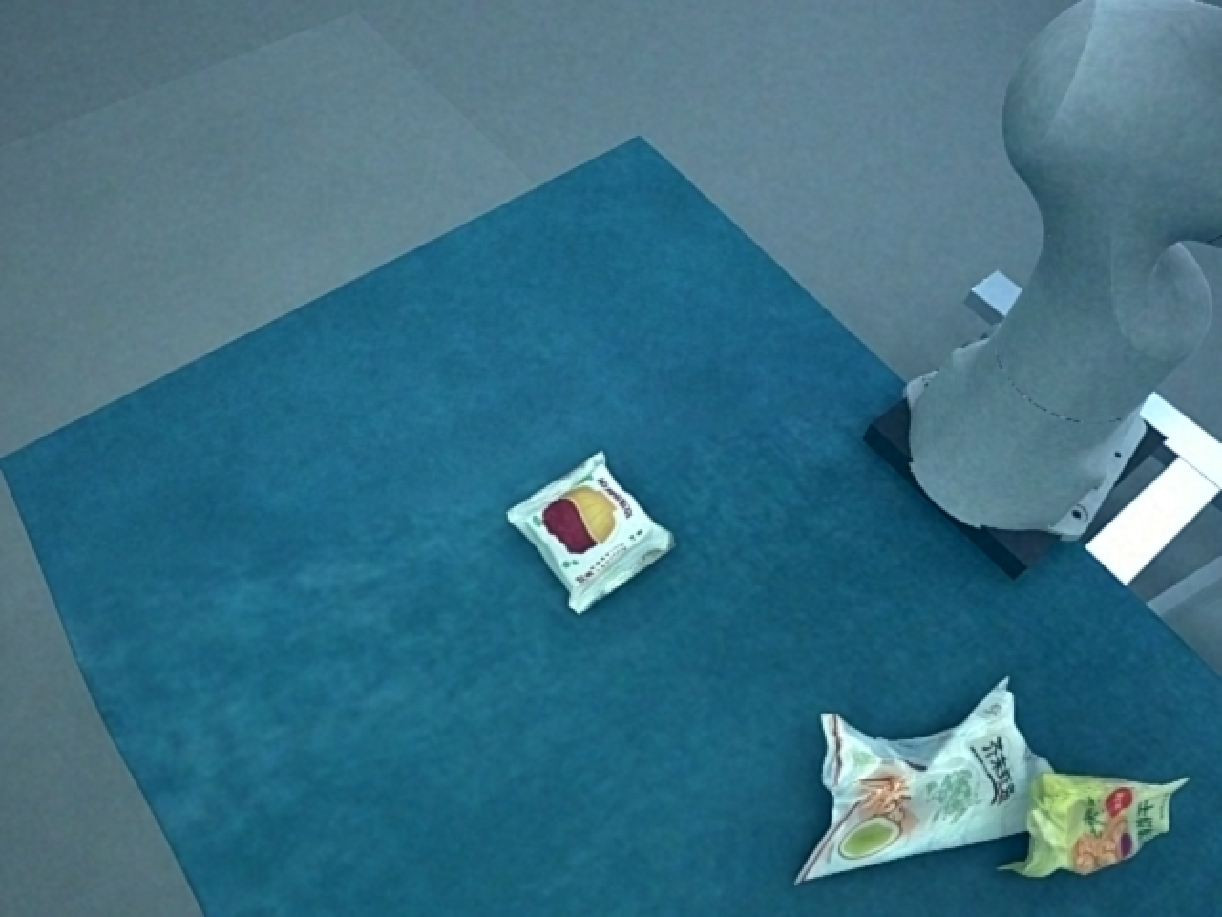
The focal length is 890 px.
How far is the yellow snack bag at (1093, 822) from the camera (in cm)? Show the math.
Physical span ≈ 6.2 cm
Edges: (1091, 872), (1095, 777)
Span in the image = √((1095 - 1091)² + (872 - 777)²) = 95 px
Depth = focal length · physical span / span in the image = 890 · 6.2 / 95 = 58.1 cm
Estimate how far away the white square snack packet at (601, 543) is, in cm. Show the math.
Physical span ≈ 10.3 cm
Edges: (556, 479), (628, 580)
Span in the image = √((628 - 556)² + (580 - 479)²) = 124 px
Depth = focal length · physical span / span in the image = 890 · 10.3 / 124 = 73.9 cm
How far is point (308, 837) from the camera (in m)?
0.600
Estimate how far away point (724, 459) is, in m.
0.773
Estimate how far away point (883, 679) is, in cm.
68.1
